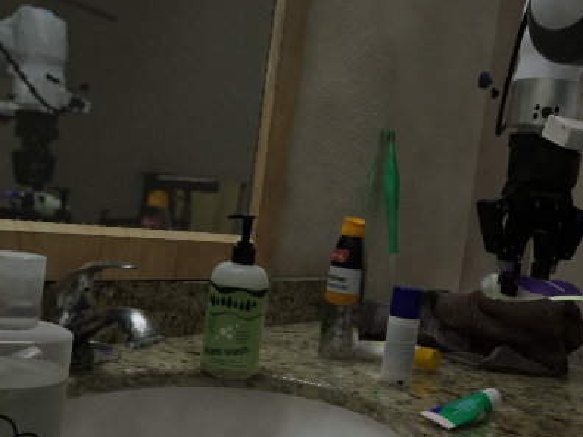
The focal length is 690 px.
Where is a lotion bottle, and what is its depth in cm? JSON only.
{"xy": [407, 309], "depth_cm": 82.5}
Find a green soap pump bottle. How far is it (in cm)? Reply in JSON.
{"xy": [228, 284], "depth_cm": 76.2}
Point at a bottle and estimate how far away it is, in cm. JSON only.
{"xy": [339, 284], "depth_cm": 92.2}
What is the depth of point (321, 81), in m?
1.182
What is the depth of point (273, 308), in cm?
111.7
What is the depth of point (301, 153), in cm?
116.0
